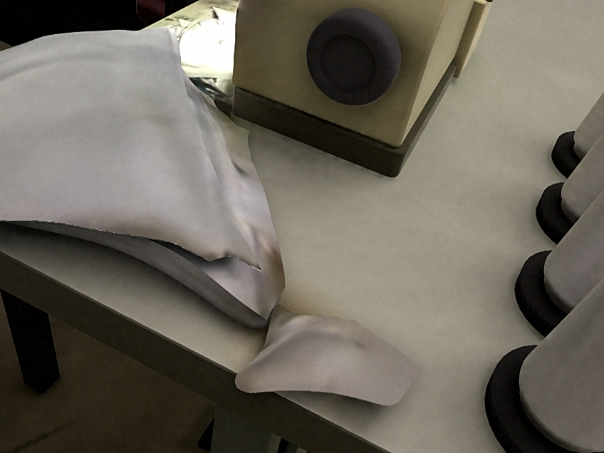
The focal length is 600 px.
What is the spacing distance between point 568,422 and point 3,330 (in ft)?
3.75

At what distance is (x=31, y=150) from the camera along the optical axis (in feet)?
1.26

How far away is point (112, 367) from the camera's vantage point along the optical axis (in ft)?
3.80

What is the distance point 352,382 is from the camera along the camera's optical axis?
30.7 centimetres

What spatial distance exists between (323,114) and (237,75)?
0.08 m

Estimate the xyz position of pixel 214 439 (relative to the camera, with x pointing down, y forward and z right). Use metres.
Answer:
(0.175, 0.494, -0.072)

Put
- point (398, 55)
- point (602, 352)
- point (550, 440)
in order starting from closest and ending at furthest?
point (602, 352) → point (550, 440) → point (398, 55)

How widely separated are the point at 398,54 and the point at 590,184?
17.4cm

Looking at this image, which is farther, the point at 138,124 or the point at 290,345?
the point at 138,124

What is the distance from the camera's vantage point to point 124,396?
112.0 cm

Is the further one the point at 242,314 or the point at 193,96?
the point at 193,96

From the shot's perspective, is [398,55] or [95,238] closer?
[95,238]

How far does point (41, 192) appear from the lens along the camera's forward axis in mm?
359

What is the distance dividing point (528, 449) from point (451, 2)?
0.30m

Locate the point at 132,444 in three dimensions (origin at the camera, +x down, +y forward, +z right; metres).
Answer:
(0.379, 1.056, -0.295)

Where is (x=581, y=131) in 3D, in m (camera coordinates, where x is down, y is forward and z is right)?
(-0.085, 0.528, 0.251)

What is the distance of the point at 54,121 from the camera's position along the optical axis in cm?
40.2

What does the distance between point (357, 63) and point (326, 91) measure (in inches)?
1.27

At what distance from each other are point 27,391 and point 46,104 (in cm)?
84.7

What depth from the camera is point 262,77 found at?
48.6cm

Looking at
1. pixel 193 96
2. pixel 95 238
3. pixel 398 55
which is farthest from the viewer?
pixel 193 96

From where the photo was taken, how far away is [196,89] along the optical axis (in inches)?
20.01

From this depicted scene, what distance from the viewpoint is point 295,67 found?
468mm
